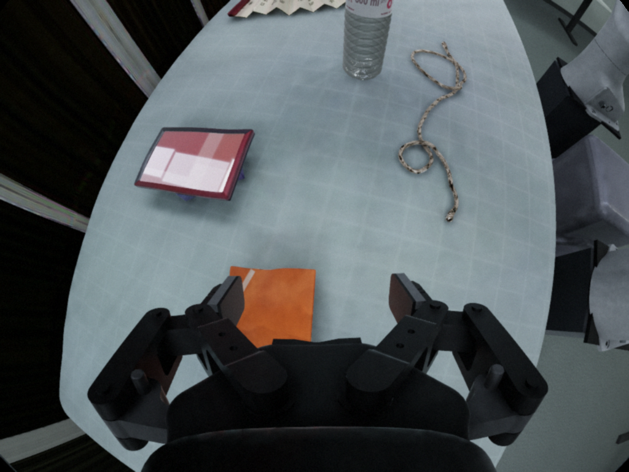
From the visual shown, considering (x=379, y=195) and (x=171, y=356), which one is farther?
(x=379, y=195)

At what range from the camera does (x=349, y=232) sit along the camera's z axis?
29.7 centimetres

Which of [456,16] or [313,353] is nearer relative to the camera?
[313,353]

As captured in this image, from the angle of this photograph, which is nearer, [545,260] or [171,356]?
[171,356]

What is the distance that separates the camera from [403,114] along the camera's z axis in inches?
12.99

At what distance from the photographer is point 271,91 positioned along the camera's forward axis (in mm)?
351

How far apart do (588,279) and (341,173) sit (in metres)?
0.437

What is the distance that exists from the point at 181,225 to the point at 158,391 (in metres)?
0.282

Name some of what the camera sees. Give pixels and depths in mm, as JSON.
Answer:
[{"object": "clear plastic water bottle", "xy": [370, 15], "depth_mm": 227}, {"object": "curled beige rope", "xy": [408, 144], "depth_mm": 310}]

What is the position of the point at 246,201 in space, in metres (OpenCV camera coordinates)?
(-0.083, -0.042, 0.313)

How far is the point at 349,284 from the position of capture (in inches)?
11.18

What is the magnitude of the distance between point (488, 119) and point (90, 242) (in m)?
0.652

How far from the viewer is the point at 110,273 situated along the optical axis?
0.303 m

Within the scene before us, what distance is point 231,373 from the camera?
60 mm

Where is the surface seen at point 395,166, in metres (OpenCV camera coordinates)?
(0.101, -0.087, 0.312)

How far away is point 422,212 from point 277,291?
189 millimetres

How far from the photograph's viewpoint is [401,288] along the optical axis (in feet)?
0.416

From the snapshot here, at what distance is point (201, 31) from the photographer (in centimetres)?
41.1
